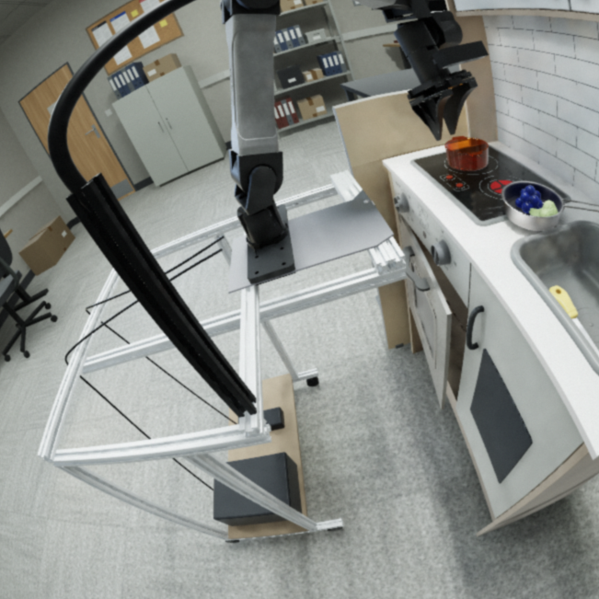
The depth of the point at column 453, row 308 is 67 cm.
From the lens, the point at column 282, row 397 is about 104 cm away.
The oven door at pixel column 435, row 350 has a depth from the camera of 64 cm.
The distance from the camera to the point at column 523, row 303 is 32 cm.
